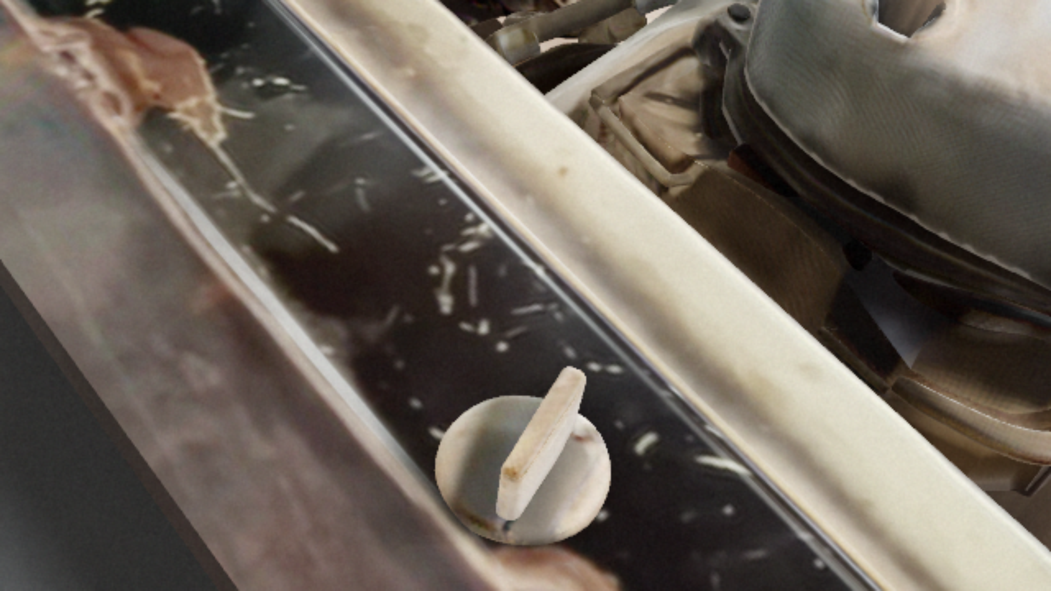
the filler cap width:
1.1 in
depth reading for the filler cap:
8.2 in
